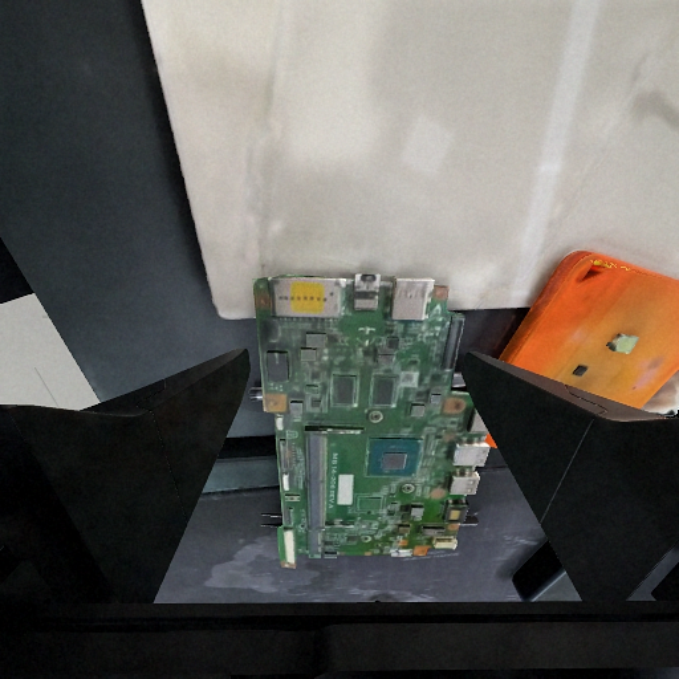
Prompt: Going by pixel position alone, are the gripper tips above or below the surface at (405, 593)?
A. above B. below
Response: A

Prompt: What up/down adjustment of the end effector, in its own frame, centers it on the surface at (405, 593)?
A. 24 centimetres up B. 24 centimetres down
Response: B

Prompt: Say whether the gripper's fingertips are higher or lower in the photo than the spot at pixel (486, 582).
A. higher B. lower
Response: A

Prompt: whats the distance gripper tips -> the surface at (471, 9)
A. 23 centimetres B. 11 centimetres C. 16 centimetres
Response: B

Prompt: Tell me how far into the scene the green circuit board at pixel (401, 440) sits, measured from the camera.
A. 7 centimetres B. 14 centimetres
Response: B

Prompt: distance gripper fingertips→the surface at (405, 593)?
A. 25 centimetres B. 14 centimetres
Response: A

